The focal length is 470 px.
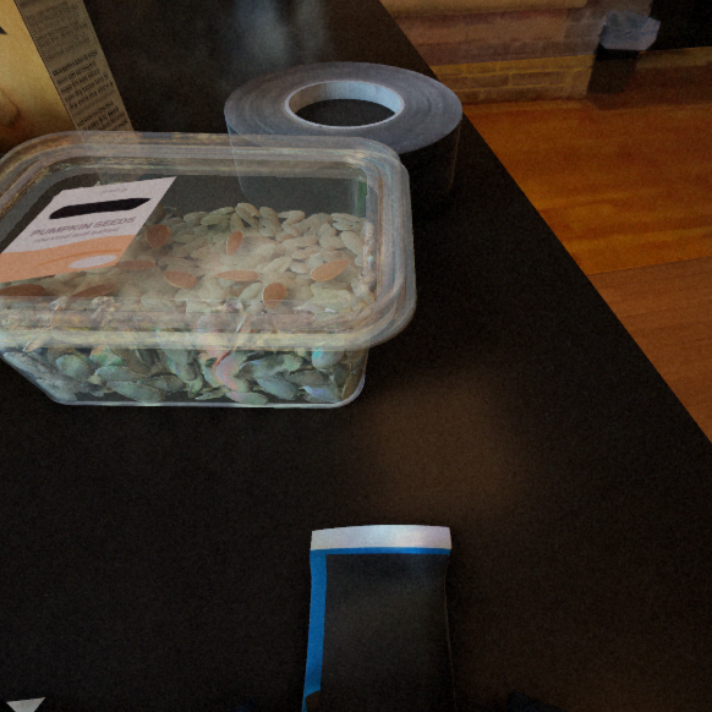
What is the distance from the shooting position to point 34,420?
0.22m

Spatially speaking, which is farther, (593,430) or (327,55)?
(327,55)

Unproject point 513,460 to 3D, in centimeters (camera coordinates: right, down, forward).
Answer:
(6.7, 4.5, 19.4)

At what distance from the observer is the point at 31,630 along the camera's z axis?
158 mm

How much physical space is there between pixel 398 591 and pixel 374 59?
0.54 metres

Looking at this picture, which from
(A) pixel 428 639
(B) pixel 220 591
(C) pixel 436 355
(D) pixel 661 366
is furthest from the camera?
(D) pixel 661 366

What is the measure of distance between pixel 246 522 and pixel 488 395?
12.0 cm

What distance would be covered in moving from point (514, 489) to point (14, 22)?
334mm

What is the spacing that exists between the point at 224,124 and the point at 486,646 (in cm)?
42.5

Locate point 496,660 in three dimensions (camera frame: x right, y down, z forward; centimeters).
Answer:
(4.6, 9.9, 14.4)

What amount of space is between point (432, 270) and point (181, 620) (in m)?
0.21

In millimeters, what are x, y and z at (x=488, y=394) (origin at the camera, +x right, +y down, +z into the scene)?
(63, 19, 218)

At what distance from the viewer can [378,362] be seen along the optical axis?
234 millimetres

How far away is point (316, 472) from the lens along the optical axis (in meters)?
0.19

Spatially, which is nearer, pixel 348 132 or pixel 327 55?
pixel 348 132

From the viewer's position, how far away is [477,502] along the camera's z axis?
0.18 m

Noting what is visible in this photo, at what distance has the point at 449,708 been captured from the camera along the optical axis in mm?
124

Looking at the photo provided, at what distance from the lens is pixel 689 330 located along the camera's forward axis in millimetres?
1256

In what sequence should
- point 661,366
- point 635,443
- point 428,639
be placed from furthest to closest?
point 661,366 > point 635,443 > point 428,639

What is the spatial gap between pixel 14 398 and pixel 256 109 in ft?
0.72

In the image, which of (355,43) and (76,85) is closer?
(76,85)

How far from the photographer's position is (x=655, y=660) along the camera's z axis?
14.2cm

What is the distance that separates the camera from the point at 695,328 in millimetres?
1262
